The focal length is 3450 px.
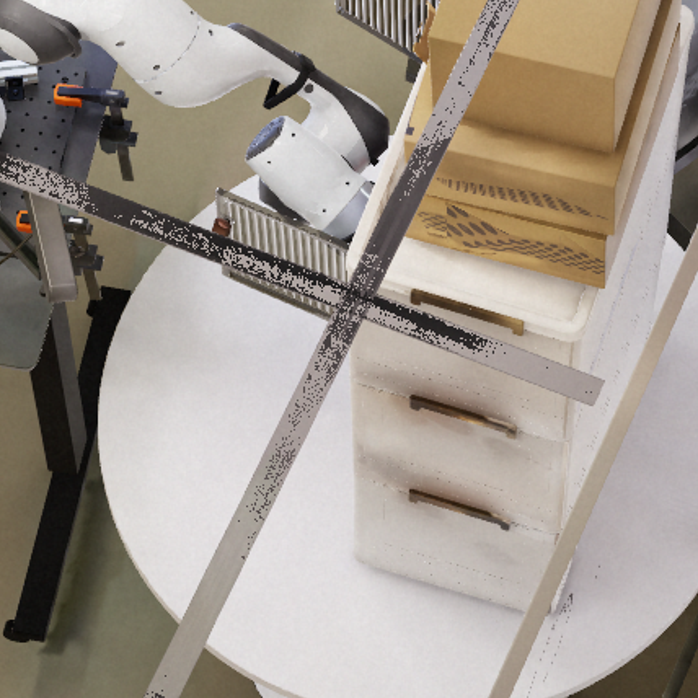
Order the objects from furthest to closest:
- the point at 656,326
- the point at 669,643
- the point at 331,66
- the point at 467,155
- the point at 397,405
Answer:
the point at 331,66 > the point at 669,643 > the point at 397,405 > the point at 467,155 > the point at 656,326

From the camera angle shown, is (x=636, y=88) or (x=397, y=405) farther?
(x=397, y=405)

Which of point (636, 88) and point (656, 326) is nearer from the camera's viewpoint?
point (656, 326)

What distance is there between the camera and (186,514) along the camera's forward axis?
4.765 m

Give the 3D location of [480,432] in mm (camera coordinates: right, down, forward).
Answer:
(162, 104, 4264)

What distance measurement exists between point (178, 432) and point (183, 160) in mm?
1132

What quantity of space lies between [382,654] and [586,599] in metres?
0.290

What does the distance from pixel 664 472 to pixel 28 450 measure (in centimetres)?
126.4

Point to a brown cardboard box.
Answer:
[483, 157]

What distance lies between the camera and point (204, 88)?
161.71 inches

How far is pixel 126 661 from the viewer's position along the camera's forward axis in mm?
5444

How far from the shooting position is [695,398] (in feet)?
15.895

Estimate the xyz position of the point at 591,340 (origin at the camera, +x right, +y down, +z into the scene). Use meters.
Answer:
(0.288, -0.011, 4.101)

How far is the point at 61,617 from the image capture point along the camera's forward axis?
548.0 cm

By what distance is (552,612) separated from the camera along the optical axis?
4684mm

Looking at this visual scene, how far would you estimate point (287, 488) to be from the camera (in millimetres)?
4783

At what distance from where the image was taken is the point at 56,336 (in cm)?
510.8

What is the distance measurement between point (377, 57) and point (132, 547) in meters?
1.484
